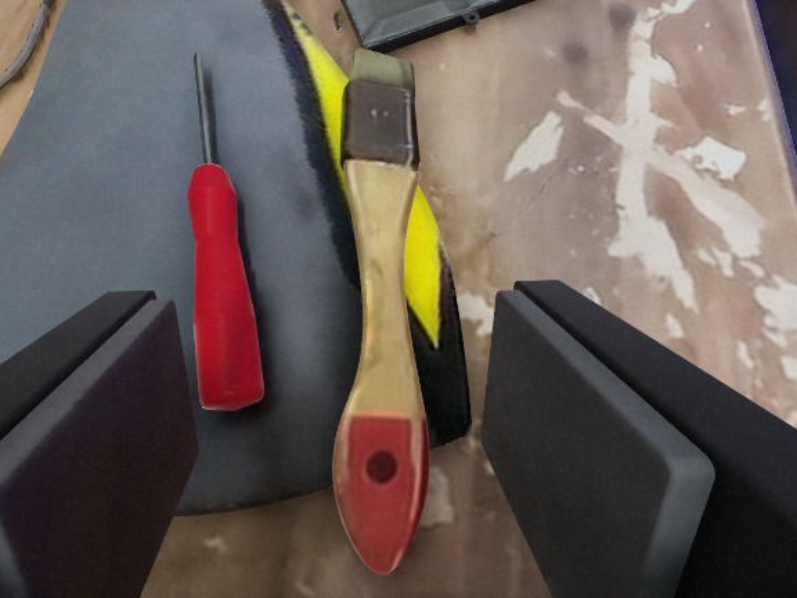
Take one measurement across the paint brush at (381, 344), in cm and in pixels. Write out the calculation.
Physical size: about 15.4 cm
Edges: (381, 54), (381, 574)
Apparent size = 574 - 54 = 520 px
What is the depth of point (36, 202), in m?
0.159
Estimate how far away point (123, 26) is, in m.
0.184
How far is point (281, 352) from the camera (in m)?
0.133
